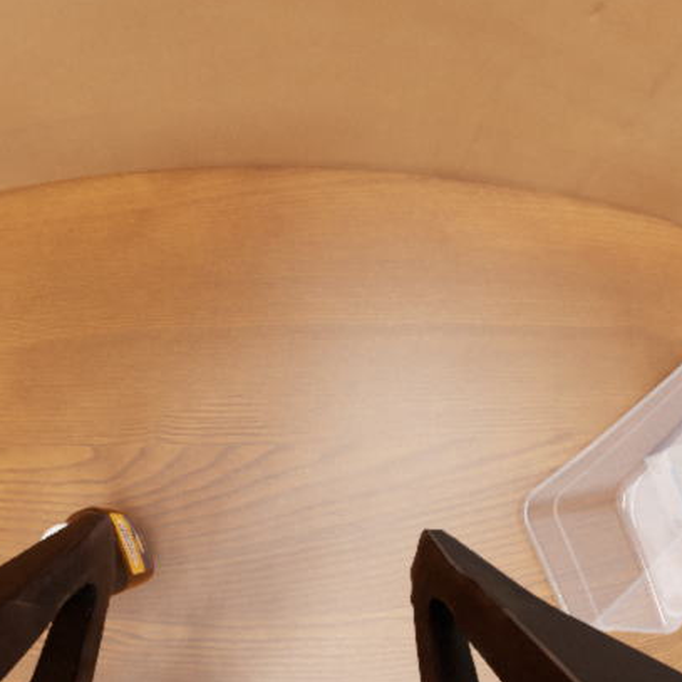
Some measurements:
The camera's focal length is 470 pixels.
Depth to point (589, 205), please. Somewhere near 47.2 cm.
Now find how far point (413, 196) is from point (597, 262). It's about 20.3 cm.
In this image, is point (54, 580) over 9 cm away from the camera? no
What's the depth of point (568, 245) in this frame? Depth: 43.8 cm.
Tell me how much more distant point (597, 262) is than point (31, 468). Point (597, 262) sits 16.5 cm further back.
